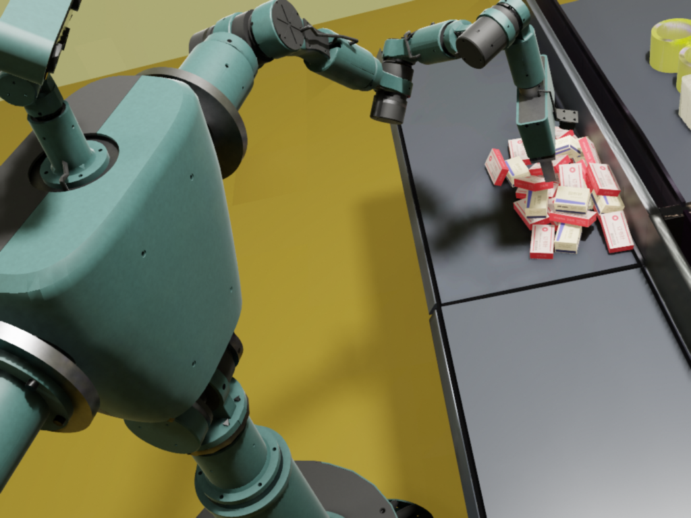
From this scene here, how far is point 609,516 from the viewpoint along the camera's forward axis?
0.929 m

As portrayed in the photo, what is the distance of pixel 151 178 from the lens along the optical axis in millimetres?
720

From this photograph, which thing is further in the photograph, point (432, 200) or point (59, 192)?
point (432, 200)

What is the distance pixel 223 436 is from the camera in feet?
3.336

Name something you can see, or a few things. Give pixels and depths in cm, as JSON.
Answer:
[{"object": "cream box", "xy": [571, 195], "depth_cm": 124.9}, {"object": "red white box", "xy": [577, 217], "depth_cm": 124.2}]

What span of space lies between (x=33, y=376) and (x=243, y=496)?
1.809 feet

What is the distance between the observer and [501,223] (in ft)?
4.396

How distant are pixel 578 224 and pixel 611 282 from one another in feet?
0.387

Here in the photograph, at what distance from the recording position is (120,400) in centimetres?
78.4

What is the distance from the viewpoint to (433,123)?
160.3 cm

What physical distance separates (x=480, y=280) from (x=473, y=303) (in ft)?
0.175

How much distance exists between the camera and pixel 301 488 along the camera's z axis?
1.207m

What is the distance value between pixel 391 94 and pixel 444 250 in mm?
290

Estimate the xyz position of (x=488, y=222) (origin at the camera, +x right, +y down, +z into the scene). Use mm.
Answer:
(259, -66, 1349)

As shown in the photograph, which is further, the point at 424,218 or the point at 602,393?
the point at 424,218

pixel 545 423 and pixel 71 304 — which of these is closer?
pixel 71 304

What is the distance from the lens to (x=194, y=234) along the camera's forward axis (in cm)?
81.1

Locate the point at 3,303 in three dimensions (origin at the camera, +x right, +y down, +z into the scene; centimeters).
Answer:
(-29.5, 3.8, 63.9)
